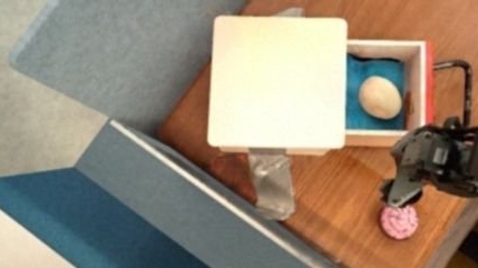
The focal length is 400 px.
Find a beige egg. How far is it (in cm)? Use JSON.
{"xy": [386, 107], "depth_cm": 47.3}
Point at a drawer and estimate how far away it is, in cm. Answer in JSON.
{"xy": [422, 103], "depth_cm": 45.9}
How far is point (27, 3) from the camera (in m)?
1.31
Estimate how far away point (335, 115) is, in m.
0.45
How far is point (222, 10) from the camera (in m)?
0.52
